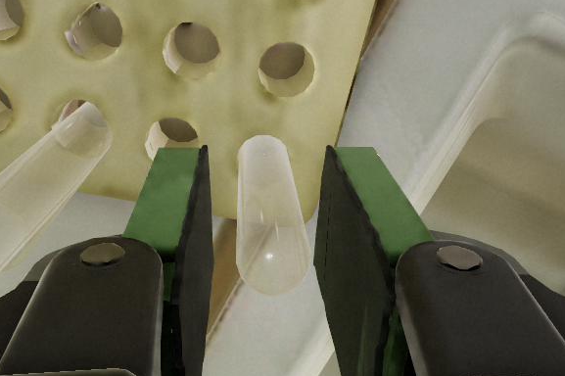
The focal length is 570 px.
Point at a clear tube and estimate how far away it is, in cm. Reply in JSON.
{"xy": [277, 272], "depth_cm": 8.0}
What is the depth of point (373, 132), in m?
0.152
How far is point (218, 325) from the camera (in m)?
0.169
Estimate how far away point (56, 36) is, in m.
0.121
